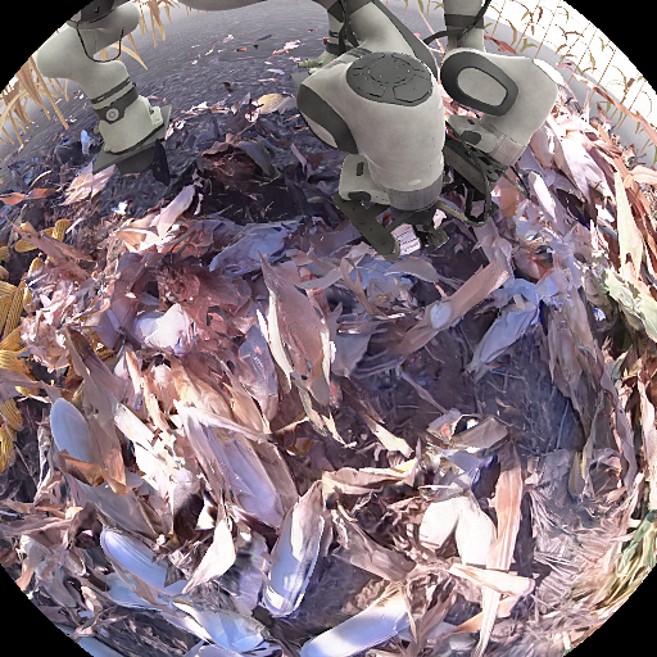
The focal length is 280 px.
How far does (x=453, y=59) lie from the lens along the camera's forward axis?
220 mm

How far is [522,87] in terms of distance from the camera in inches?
8.18

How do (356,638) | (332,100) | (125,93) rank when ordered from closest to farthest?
(332,100), (356,638), (125,93)

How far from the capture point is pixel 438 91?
153 millimetres

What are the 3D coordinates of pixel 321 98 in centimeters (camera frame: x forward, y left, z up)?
(20.5, 0.7, 22.4)

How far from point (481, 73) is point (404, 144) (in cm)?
22.7

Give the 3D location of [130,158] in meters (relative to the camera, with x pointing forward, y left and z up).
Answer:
(0.533, 0.553, 0.474)

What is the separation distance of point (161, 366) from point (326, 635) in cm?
54.6

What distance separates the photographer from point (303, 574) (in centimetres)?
28.5

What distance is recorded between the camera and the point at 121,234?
433mm

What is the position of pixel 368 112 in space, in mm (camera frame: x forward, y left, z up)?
(168, -31, 167)

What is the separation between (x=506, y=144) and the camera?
11.54 inches

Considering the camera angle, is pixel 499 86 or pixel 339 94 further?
pixel 499 86

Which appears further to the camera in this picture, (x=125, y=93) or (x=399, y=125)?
(x=125, y=93)

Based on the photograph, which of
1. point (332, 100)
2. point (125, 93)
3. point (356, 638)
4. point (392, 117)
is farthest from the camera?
point (125, 93)

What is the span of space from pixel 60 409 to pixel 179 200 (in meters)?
0.440

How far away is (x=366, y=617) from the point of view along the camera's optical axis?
0.283m

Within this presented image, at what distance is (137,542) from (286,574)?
0.800 ft

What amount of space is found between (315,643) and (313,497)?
0.315m

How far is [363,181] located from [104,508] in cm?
56.4

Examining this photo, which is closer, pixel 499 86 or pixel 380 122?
pixel 380 122

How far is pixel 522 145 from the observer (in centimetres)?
28.6

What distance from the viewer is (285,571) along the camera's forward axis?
27.9cm
